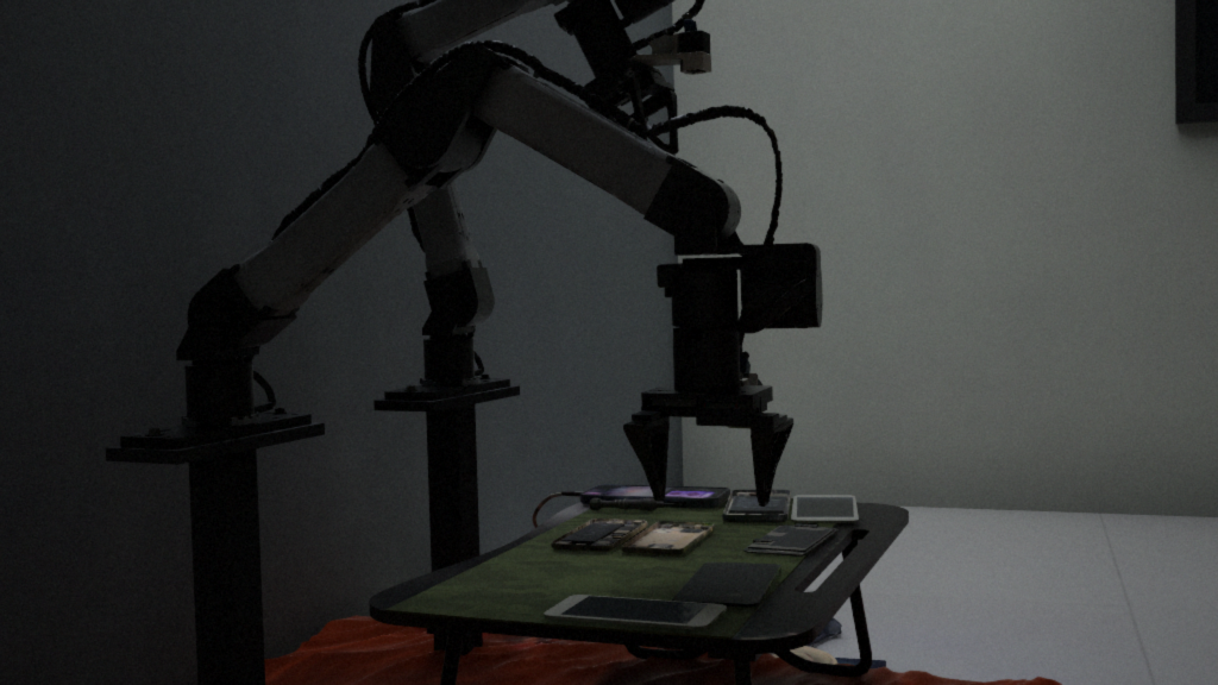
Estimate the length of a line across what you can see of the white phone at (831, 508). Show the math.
Actual size ~ 7.3 cm
Opposite edges: (792, 508), (857, 508)
Size in the image = 857 - 792 = 65 px
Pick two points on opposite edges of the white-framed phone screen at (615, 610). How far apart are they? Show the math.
Actual size ~ 14.1 cm
Opposite edges: (553, 606), (718, 617)
Size in the image = sqrt((718 - 553)**2 + (617 - 606)**2) = 165 px
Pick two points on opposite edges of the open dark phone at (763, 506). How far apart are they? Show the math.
Actual size ~ 7.5 cm
Opposite edges: (725, 506), (789, 506)
Size in the image = 789 - 725 = 64 px
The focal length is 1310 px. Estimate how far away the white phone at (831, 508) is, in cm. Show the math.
Depth = focal length * actual size / size in the image = 1310 * 7.3 / 65 = 147.1 cm
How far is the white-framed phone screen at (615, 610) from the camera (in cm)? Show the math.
Depth = focal length * actual size / size in the image = 1310 * 14.1 / 165 = 111.9 cm
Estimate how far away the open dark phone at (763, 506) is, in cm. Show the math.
Depth = focal length * actual size / size in the image = 1310 * 7.5 / 64 = 153.5 cm
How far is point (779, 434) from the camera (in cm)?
113.1
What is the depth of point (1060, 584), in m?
2.411
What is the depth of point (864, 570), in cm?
123.4
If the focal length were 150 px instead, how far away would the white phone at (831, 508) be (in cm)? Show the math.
Depth = focal length * actual size / size in the image = 150 * 7.3 / 65 = 16.8 cm
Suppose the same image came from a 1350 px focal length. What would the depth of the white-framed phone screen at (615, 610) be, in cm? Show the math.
Depth = focal length * actual size / size in the image = 1350 * 14.1 / 165 = 115.4 cm
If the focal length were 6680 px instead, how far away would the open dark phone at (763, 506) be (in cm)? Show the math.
Depth = focal length * actual size / size in the image = 6680 * 7.5 / 64 = 782.8 cm
